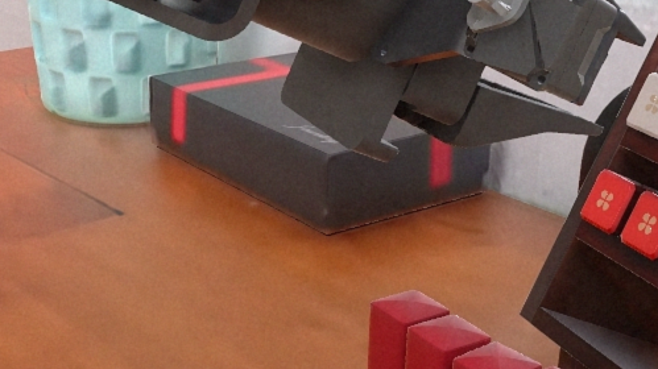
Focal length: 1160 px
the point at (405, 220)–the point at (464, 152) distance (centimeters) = 6
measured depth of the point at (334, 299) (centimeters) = 59
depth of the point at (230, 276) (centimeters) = 61
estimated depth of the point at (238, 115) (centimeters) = 71
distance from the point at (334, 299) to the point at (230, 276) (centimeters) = 6
